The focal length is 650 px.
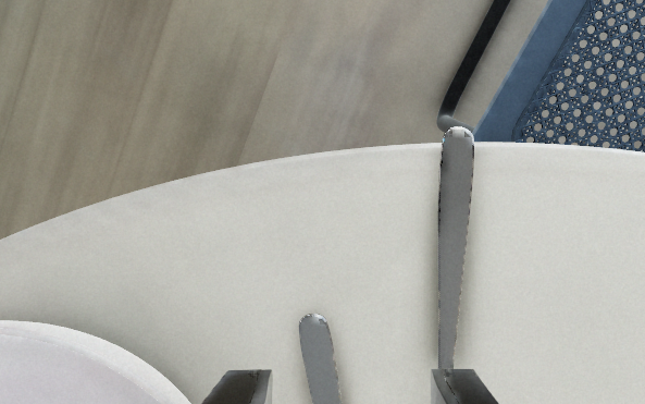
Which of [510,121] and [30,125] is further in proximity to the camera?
[30,125]

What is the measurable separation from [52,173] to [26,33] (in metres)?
0.221

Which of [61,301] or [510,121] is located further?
[510,121]

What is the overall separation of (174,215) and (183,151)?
2.631 ft

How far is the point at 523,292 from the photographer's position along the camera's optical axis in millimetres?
271

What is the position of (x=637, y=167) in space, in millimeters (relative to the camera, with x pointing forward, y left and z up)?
(259, -130, 14)

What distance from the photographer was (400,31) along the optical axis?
1.003 m

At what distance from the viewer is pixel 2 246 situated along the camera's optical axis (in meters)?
0.282

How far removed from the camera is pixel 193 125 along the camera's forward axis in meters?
1.044

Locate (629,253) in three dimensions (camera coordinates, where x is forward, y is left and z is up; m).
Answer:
(0.265, -0.129, -0.022)

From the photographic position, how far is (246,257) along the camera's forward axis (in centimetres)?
27.4

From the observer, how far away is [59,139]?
3.469 feet

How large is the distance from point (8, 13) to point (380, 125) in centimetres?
60.0

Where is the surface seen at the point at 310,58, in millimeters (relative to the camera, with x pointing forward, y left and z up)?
(1016, 18, 225)

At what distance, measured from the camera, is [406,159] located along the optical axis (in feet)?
0.867

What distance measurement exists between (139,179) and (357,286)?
2.794ft

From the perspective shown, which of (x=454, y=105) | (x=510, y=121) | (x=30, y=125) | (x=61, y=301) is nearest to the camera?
(x=61, y=301)

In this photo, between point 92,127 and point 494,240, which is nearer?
point 494,240

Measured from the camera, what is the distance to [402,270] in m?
0.272

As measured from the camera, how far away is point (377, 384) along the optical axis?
0.929 feet

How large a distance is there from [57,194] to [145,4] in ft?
1.107

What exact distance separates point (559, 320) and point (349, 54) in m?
0.794

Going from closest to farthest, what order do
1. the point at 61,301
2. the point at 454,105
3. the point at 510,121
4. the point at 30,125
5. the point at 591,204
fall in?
the point at 591,204 → the point at 61,301 → the point at 510,121 → the point at 454,105 → the point at 30,125
